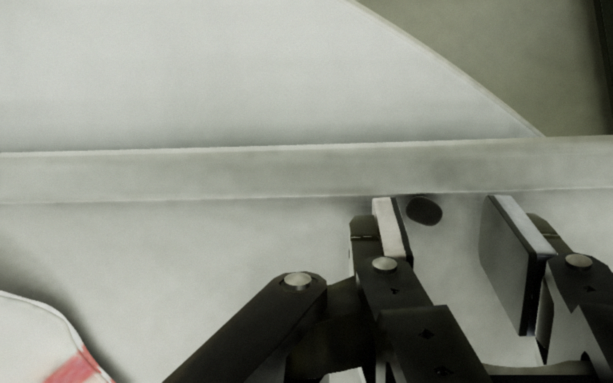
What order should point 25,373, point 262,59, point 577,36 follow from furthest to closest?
point 577,36, point 25,373, point 262,59

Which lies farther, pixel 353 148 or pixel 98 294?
pixel 98 294

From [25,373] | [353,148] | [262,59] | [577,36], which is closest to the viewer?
[353,148]

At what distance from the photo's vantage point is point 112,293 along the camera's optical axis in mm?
192

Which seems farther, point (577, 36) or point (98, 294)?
point (577, 36)

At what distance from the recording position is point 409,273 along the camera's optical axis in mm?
124

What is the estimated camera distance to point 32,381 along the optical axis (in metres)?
0.190

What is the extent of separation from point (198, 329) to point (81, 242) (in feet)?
0.152

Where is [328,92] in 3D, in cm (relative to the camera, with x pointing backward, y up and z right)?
(-17.0, 2.8, 0.6)

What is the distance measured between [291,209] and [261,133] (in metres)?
0.024

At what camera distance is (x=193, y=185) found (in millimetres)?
149

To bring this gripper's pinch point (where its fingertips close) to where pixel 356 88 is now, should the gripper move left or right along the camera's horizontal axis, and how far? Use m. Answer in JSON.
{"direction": "left", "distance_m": 0.023}

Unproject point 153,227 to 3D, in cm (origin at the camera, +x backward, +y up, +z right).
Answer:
(-18.3, -1.1, -4.6)

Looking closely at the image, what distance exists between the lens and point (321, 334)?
4.67 inches

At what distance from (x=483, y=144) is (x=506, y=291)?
0.037 meters

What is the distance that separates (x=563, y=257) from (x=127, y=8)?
0.126 meters

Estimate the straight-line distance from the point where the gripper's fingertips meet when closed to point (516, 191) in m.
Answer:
0.027

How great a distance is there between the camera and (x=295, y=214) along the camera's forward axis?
7.10 inches

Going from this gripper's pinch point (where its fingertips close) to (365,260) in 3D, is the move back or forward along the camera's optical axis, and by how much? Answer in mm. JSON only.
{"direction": "back", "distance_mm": 42}

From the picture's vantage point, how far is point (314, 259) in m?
0.186

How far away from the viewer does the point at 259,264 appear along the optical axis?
0.187 m

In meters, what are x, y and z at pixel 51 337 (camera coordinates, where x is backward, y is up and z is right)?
(-0.183, -0.045, -0.078)

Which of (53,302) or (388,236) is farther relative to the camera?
(53,302)

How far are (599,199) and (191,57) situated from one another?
0.410ft

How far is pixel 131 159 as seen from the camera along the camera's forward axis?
5.79 inches

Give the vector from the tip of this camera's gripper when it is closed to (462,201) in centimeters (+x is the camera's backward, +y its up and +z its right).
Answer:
(-0.7, 0.8, 0.9)

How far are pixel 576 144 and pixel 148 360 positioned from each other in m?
0.147
